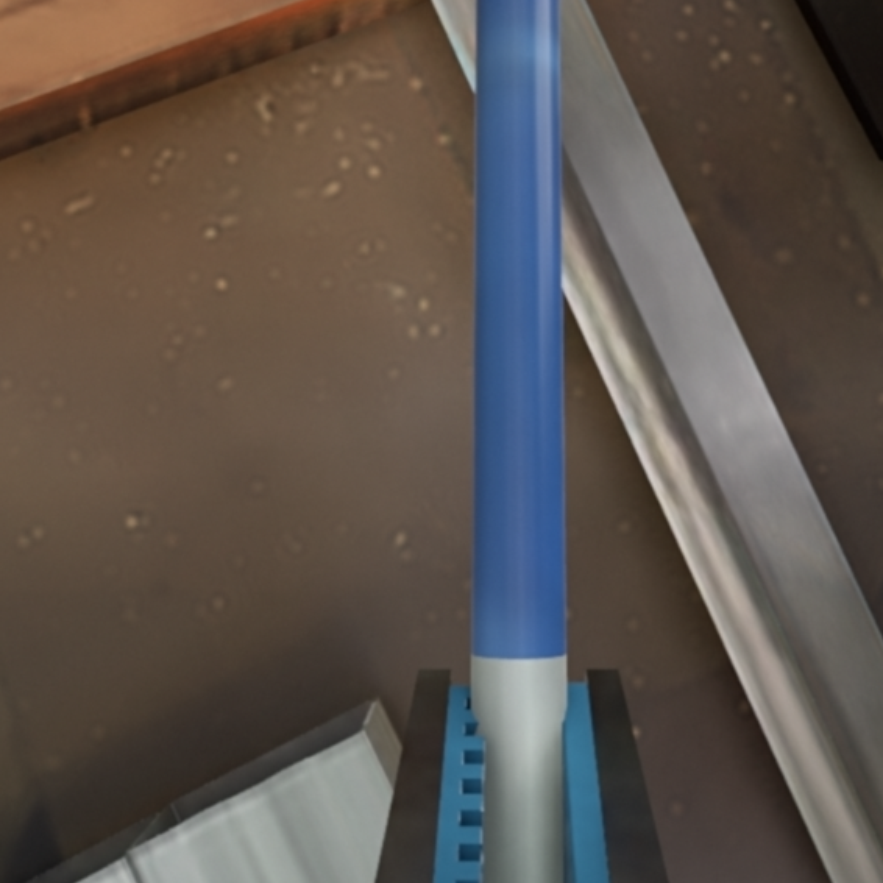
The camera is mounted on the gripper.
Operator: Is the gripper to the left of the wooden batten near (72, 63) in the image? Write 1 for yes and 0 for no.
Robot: 0
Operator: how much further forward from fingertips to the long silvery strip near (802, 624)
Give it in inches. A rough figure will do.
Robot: Approx. 6 in.
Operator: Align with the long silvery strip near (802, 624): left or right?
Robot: Right.
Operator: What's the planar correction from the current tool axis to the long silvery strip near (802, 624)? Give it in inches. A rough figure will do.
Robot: Right 3 in, then down 4 in.
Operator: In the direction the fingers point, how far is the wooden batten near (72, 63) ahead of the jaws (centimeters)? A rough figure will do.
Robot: Approx. 23 cm.
